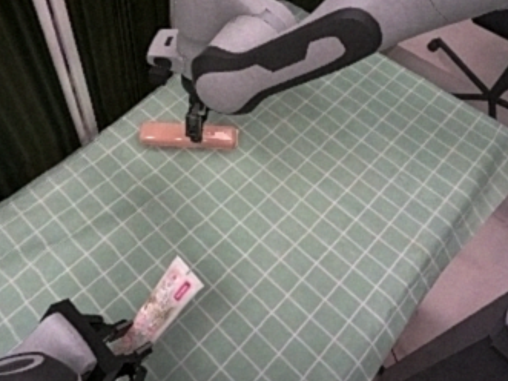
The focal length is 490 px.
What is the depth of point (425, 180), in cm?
94.4
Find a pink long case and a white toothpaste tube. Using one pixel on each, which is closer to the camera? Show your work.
Pink long case: at (160, 135), depth ≈ 95.9 cm
White toothpaste tube: at (160, 306), depth ≈ 62.8 cm
Depths: 62.8 < 95.9
Closer: white toothpaste tube
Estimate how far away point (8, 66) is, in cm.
77.8
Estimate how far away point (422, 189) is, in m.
0.93
